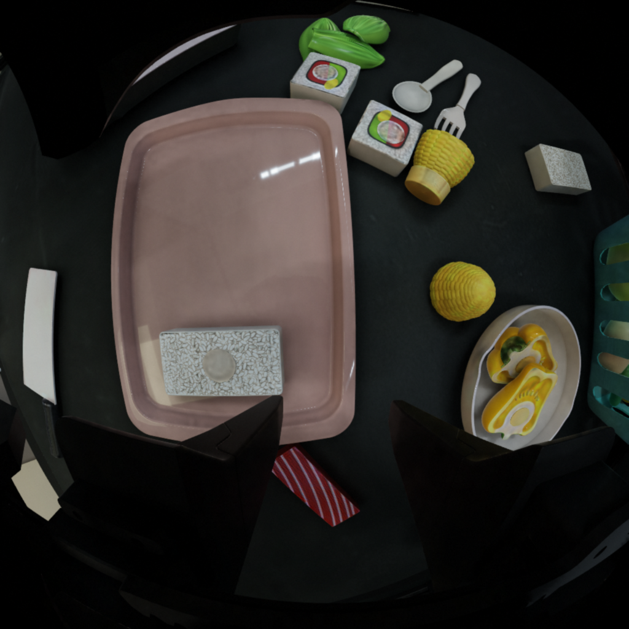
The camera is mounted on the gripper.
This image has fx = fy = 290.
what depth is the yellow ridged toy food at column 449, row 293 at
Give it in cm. approx. 15.5 centimeters
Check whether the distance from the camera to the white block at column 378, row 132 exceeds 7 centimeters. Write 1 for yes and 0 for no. 1
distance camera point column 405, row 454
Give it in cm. approx. 8.5 centimeters
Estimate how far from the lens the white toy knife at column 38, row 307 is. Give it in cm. approx. 15.5 centimeters
